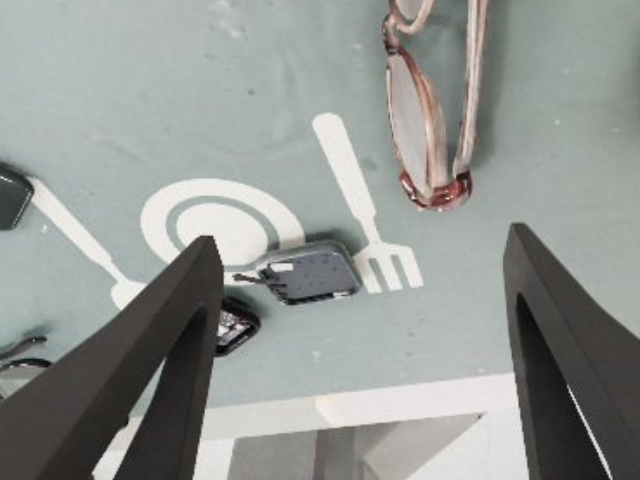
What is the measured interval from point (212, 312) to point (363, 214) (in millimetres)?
127

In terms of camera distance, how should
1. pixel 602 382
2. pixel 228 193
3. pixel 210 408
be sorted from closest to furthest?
pixel 602 382 → pixel 228 193 → pixel 210 408

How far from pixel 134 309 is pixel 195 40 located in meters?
0.117

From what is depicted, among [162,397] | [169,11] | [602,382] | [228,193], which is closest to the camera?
[602,382]

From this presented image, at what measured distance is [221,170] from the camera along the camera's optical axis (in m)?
0.233

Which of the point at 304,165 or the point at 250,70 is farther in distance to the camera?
the point at 304,165

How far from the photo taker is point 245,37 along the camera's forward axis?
18.6cm

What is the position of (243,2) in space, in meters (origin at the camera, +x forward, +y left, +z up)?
(0.177, 0.023, 0.075)

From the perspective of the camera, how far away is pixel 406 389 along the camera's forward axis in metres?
0.365

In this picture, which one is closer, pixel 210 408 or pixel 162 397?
pixel 162 397

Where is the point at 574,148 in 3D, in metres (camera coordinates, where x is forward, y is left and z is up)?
(0.206, -0.099, 0.036)

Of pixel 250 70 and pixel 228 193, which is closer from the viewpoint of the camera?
pixel 250 70

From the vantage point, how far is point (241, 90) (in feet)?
0.665

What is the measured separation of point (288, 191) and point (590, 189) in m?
0.126

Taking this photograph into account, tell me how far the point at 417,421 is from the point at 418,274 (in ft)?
2.184

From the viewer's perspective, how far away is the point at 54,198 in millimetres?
255

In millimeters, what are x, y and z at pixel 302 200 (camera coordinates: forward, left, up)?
(242, 6, 18)

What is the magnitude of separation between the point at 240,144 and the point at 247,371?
18.3cm

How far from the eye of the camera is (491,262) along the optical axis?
262 mm

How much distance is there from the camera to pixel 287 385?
372mm

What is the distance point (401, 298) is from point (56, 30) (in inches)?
7.49

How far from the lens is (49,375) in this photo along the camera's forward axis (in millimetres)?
89

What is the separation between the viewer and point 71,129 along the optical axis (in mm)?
224
